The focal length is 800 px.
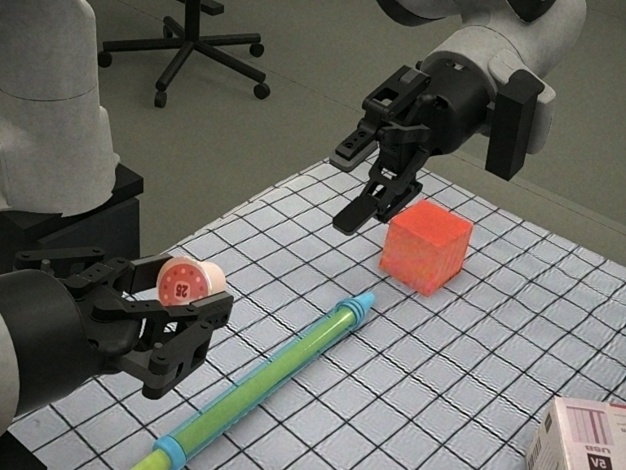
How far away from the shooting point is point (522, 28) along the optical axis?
2.364 ft

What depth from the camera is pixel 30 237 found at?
0.90m

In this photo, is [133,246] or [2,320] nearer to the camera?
[2,320]

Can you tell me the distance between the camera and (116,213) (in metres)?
0.97

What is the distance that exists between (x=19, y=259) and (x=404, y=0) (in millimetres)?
461

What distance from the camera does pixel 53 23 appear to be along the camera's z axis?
0.80 m

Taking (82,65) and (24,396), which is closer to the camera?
(24,396)

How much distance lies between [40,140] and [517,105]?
0.52 metres

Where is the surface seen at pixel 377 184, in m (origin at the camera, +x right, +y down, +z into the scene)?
(0.058, -0.045, 0.710)

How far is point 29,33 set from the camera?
0.80m

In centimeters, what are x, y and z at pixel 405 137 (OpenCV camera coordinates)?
(7.6, -8.0, 65.2)

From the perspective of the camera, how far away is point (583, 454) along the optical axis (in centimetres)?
62.7

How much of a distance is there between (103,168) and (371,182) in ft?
1.26

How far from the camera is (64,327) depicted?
414mm

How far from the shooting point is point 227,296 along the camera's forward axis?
20.62 inches

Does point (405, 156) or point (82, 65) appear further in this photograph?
point (82, 65)

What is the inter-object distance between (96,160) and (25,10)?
20.2cm
